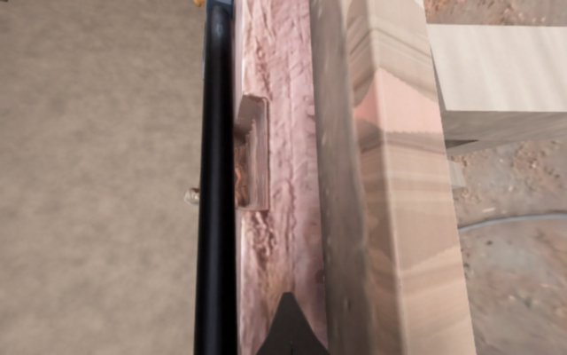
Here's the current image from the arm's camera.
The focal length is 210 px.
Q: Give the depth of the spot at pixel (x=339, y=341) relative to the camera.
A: Around 101 mm.
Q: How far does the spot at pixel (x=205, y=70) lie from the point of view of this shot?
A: 161 mm.
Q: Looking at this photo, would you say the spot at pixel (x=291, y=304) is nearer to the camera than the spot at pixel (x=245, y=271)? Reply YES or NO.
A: YES
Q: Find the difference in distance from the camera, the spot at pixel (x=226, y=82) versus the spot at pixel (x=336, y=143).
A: It's 47 mm farther away.
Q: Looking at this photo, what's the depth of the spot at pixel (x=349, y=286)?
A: Estimated at 95 mm.
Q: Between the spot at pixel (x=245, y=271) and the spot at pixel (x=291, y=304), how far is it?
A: About 31 mm.
